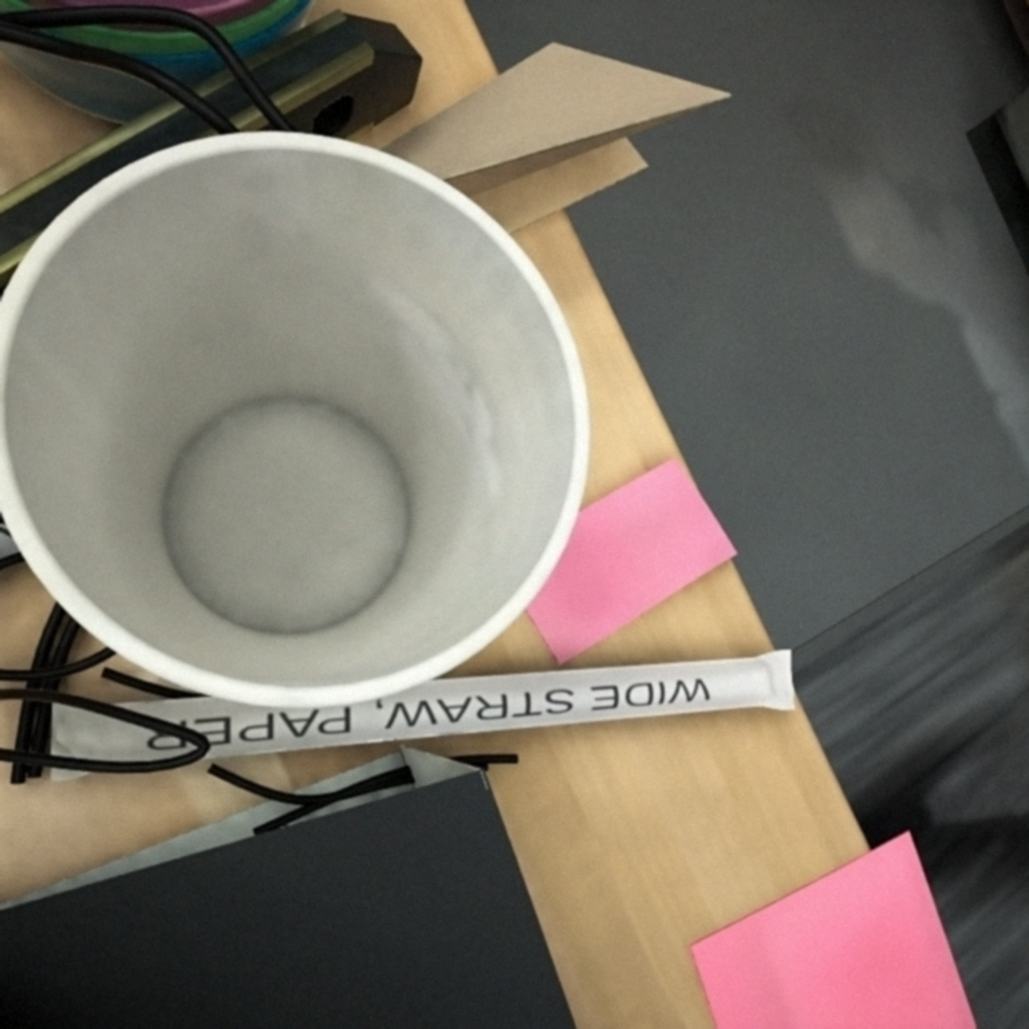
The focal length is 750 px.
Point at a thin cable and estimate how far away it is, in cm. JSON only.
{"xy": [99, 657], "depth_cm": 20.3}
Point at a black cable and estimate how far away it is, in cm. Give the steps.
Position in the image: (150, 73)
Opposite edges: (6, 22), (226, 116)
Size in pixels = √((226 − 6)² + (116 − 22)²) = 239 px
Real size ≈ 4.9 cm
Distance = focal length × real size / size in pixels = 750 × 4.9 / 239 = 15.4 cm
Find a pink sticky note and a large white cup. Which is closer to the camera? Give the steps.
Pink sticky note: at (681, 532), depth ≈ 27.7 cm
Large white cup: at (338, 527), depth ≈ 24.1 cm
Compare the depths: 24.1 < 27.7
Closer: large white cup
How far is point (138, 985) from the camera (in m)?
0.187
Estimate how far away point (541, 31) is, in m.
1.501
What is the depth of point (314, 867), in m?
0.184
